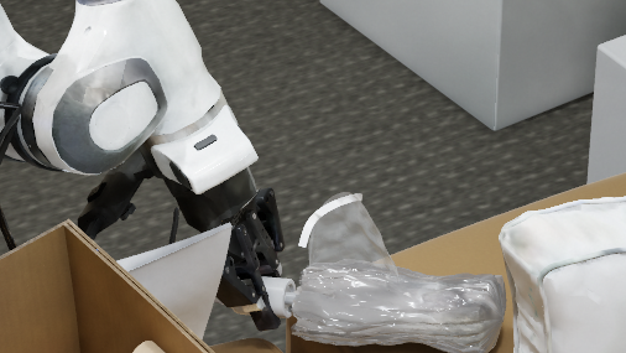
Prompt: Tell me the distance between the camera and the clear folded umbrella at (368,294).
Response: approx. 2.82 m

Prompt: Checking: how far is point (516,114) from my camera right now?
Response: approx. 4.02 m

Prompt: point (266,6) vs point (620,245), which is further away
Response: point (266,6)

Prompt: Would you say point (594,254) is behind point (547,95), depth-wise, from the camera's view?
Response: no

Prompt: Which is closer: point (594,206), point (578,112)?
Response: point (594,206)

